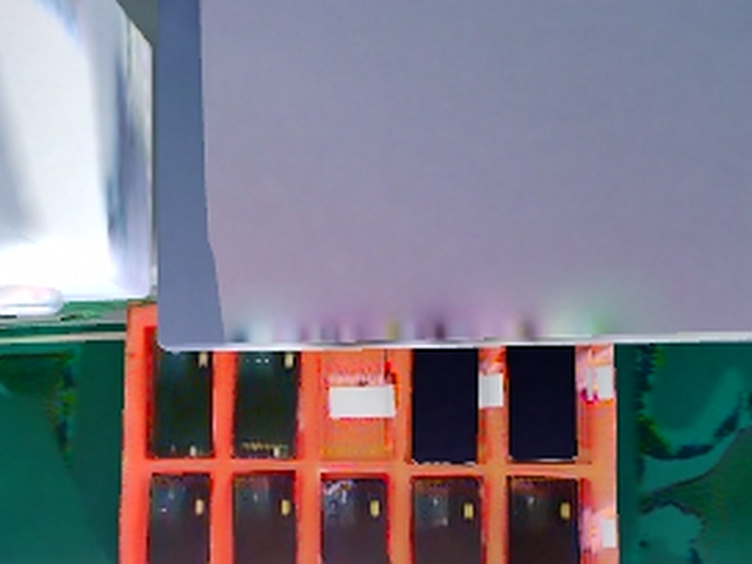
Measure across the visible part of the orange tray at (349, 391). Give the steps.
True size ≈ 56.9 cm
Opposite edges: (121, 465), (616, 485)
Size in pixels = √((616 − 121)² + (485 − 465)²) = 495 px
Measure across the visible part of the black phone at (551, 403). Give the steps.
True size ≈ 7.5 cm
Opposite edges: (508, 403), (577, 403)
Size in pixels = 577 − 508 = 69 px
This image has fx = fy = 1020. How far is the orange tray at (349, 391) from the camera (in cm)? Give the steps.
Depth = focal length × true size ÷ size in pixels = 1020 × 56.9 ÷ 495 = 117.2 cm
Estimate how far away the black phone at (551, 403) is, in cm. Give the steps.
Depth = focal length × true size ÷ size in pixels = 1020 × 7.5 ÷ 69 = 110.9 cm
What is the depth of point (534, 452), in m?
1.142
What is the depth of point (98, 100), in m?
0.714
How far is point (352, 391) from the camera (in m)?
1.196
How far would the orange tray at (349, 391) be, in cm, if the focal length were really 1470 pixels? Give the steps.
Depth = focal length × true size ÷ size in pixels = 1470 × 56.9 ÷ 495 = 169.0 cm
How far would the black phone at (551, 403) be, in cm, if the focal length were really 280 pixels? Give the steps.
Depth = focal length × true size ÷ size in pixels = 280 × 7.5 ÷ 69 = 30.4 cm
